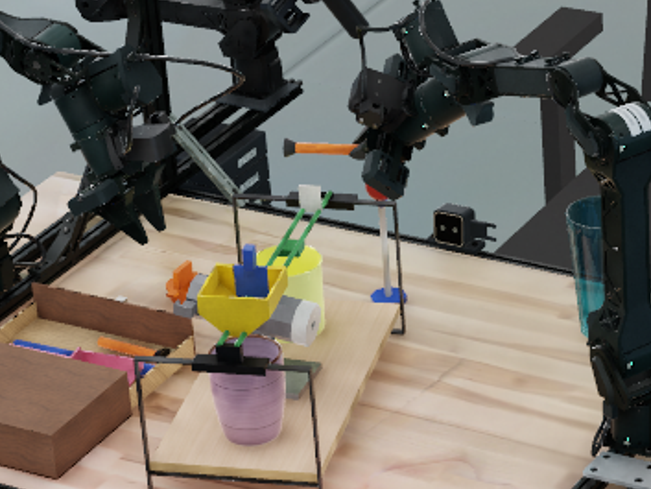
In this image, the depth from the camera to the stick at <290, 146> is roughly 3.91 m.
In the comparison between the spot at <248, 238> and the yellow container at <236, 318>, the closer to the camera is the yellow container at <236, 318>.
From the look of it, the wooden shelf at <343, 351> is 3.89 m from the camera.
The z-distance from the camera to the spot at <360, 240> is 4.23 m.
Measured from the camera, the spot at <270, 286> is 3.66 m away.
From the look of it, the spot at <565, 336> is 3.97 m from the camera.
